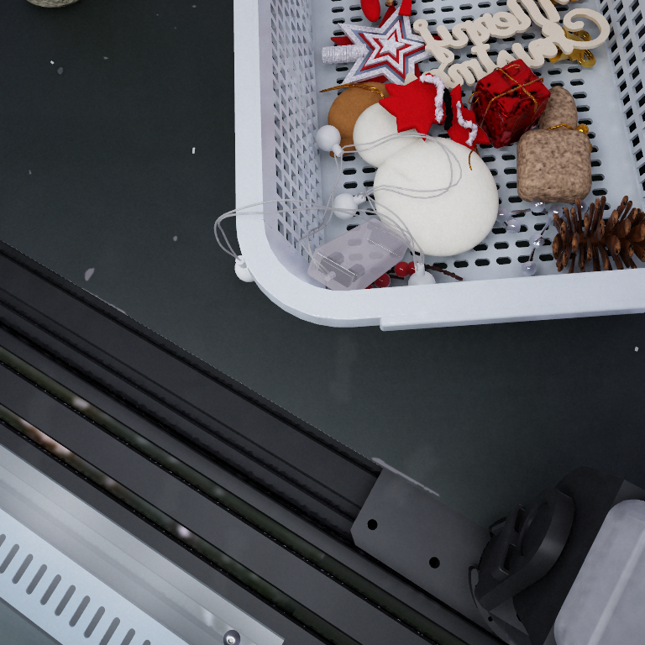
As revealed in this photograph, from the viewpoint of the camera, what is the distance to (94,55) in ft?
1.359

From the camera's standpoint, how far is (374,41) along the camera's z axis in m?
0.379

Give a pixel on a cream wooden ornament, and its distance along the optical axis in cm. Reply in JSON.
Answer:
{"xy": [472, 29], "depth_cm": 37.0}

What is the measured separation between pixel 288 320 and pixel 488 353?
12.7 cm

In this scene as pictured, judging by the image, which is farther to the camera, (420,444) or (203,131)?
(203,131)

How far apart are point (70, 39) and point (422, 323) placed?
379mm

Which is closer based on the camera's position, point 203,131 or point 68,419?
point 68,419

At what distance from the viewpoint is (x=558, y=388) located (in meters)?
0.321

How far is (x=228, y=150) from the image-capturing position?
38.2 cm

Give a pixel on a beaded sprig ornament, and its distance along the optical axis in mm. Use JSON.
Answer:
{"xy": [533, 241], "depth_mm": 334}

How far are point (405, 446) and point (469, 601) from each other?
0.090 m

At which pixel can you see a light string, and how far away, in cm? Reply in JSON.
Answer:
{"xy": [331, 138], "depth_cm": 35.2}

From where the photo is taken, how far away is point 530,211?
344 millimetres

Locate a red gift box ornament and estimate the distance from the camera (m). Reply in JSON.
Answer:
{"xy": [523, 98], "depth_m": 0.329}

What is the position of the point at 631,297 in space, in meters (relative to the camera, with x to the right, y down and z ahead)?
(0.130, -0.010, 0.225)

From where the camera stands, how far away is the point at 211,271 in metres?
0.360

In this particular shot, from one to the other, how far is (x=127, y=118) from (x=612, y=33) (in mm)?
356

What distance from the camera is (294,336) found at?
1.126ft

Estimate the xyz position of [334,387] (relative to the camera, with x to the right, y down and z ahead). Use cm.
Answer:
(0.8, 4.0, 33.2)

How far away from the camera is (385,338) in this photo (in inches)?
13.30

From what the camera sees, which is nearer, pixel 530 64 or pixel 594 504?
pixel 594 504

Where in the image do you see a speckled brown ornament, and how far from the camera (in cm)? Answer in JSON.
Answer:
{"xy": [558, 157], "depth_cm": 33.3}

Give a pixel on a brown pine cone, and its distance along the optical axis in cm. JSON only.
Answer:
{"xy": [621, 240], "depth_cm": 30.1}
